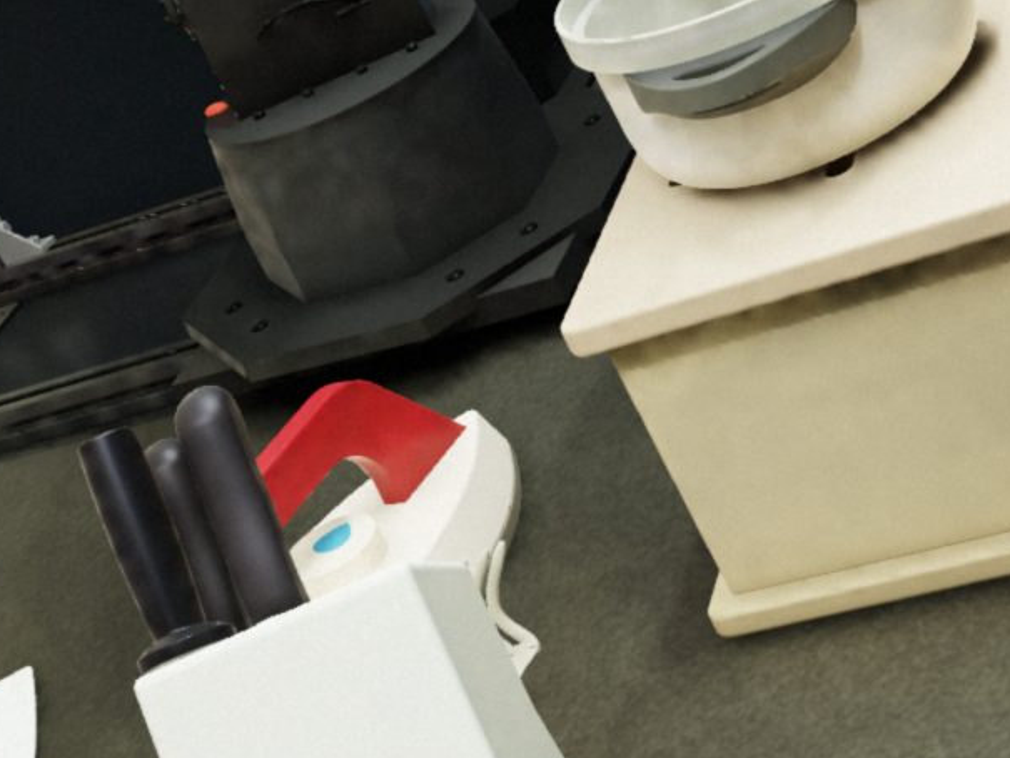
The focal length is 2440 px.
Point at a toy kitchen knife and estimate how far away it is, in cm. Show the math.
Location: (252, 550)
Endpoints: (208, 514), (268, 491)
Apparent span = sqrt((268 - 208)^2 + (514 - 491)^2) = 64 px
Real span: about 1.5 cm
Distance from the camera = focal length * real span / apparent span = 2440 * 1.5 / 64 = 57.2 cm
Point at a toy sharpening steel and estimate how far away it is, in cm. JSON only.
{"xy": [122, 488], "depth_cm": 56.0}
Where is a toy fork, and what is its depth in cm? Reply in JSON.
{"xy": [528, 648], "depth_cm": 62.0}
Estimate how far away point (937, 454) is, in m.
0.661
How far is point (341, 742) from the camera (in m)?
0.534
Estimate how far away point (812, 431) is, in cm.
66.8
